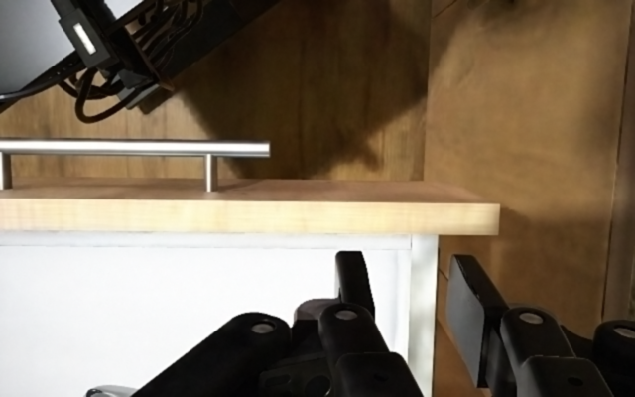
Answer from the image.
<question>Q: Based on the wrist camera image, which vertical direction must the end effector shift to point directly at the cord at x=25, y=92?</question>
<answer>up</answer>
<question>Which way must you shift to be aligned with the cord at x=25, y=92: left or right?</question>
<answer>left</answer>
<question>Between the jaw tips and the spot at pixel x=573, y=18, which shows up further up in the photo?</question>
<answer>the spot at pixel x=573, y=18</answer>
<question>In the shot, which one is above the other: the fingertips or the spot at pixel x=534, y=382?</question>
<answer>the fingertips</answer>
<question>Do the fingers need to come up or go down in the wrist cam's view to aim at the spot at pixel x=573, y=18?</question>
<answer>up</answer>
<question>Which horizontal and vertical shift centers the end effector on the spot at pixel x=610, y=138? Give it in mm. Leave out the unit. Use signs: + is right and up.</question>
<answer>[176, 0]</answer>
